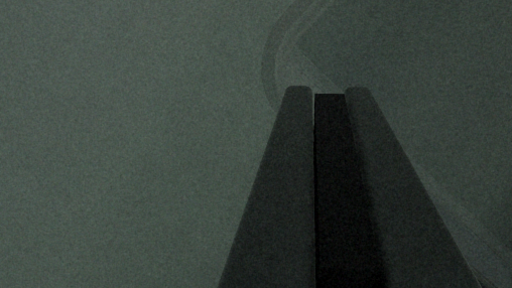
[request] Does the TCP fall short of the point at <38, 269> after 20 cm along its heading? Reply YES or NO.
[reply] NO
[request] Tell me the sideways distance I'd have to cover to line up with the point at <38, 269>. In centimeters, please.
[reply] 11.2 cm left
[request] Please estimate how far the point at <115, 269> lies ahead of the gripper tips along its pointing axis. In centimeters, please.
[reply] 11.6 cm
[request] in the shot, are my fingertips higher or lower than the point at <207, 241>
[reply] higher
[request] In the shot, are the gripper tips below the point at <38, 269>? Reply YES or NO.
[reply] NO
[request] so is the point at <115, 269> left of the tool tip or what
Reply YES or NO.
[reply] YES
